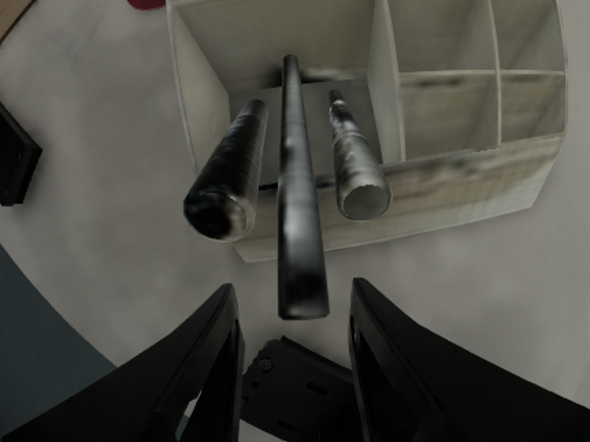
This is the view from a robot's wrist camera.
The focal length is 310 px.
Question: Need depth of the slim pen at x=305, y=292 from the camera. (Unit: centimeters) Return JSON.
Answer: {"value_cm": 11.0}

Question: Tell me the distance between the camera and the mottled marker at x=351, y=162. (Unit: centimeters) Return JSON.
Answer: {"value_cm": 11.7}

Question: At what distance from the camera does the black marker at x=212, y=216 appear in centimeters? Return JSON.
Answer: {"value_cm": 11.4}

